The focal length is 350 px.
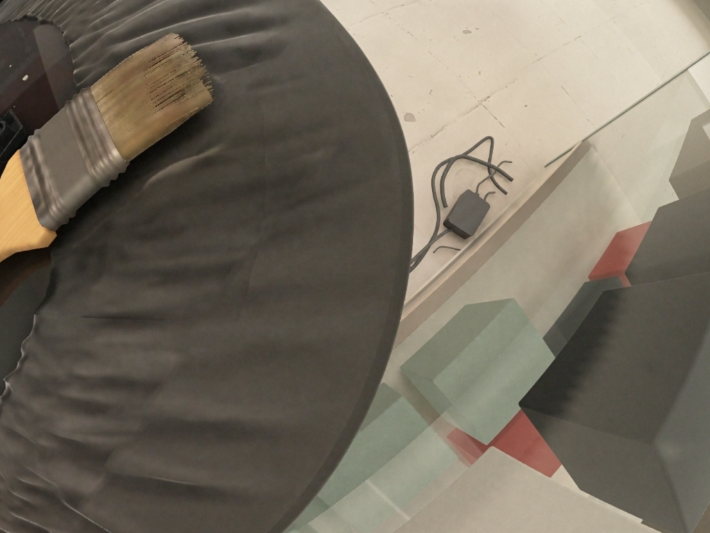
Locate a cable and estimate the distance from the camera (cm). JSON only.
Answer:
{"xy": [453, 159], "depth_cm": 59.5}

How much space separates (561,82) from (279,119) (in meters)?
0.93

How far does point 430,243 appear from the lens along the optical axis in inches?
22.24

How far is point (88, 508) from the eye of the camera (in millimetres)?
65

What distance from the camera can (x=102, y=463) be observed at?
0.07 metres

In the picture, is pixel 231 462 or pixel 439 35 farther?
pixel 439 35

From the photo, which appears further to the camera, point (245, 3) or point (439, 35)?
point (439, 35)

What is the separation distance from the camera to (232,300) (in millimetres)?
90

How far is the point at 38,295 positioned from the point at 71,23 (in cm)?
12.2

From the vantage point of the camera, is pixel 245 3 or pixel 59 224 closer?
pixel 59 224

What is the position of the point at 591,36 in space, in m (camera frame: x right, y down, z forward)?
(0.773, -0.753, 0.790)

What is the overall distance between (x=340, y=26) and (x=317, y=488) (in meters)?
0.15

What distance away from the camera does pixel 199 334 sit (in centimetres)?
8.6

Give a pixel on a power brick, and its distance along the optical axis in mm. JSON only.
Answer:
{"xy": [469, 205], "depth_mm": 568}

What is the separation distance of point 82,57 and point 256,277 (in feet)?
0.39

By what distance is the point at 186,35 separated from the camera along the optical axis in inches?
3.93

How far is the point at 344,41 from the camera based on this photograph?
0.354 ft

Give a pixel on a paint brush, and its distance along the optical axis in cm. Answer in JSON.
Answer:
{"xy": [83, 149], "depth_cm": 7.4}

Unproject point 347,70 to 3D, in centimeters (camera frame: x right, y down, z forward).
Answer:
(-0.2, -6.6, 10.6)

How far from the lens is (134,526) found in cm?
6.9
